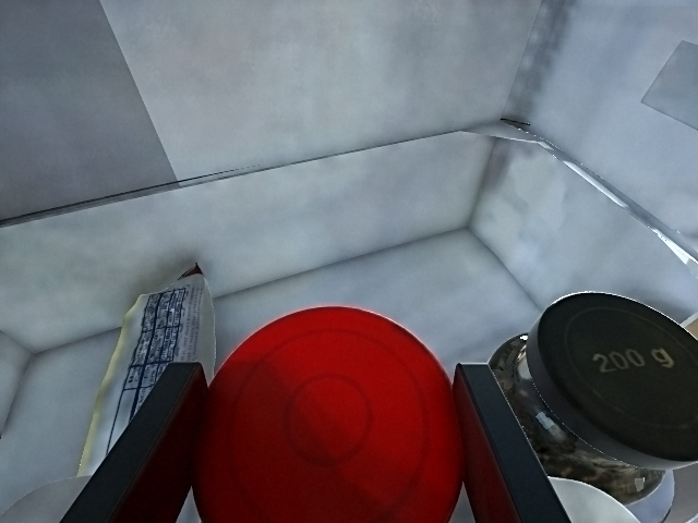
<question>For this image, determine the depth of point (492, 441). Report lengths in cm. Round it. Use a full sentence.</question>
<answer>The distance from the camera to point (492, 441) comes out to 6 cm.</answer>
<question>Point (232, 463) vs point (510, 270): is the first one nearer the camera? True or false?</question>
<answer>true</answer>
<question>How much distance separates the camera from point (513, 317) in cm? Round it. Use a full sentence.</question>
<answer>The distance between the lens and point (513, 317) is 23 cm.</answer>
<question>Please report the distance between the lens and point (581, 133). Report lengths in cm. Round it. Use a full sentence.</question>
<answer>Point (581, 133) appears at a camera distance of 19 cm.</answer>
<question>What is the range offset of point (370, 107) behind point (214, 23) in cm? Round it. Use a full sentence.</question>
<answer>Point (370, 107) is more remote from the camera than point (214, 23) by 5 cm.</answer>
